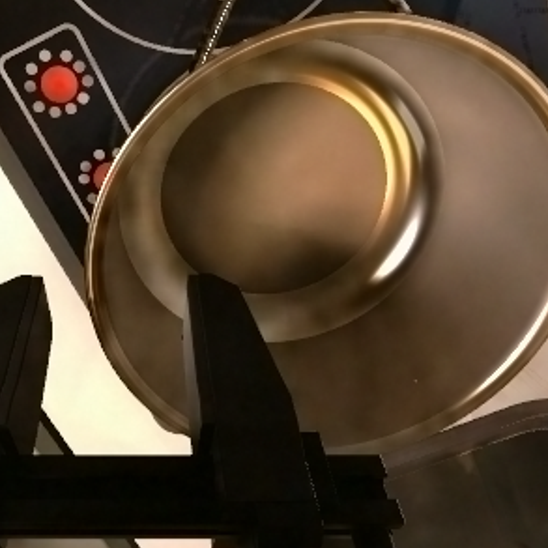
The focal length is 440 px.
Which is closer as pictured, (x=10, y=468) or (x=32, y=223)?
(x=10, y=468)

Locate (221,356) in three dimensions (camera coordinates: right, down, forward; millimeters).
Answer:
(-12, 14, 95)

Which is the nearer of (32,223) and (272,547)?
(272,547)

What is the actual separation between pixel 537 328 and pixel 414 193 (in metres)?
0.052

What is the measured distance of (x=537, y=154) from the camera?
0.124m

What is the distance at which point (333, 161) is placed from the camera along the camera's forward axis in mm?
159

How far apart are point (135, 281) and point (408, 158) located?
4.04 inches

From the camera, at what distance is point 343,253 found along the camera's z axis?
180 mm

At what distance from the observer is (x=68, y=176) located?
0.136m

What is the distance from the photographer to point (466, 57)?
0.328ft

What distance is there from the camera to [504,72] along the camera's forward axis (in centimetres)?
10.3

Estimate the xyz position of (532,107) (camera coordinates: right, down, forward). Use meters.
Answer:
(0.055, -0.040, 0.110)

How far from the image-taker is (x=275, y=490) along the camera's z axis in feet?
0.268

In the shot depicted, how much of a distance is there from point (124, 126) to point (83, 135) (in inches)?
0.57

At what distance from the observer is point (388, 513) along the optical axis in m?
0.094

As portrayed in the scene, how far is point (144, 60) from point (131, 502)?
0.368 ft
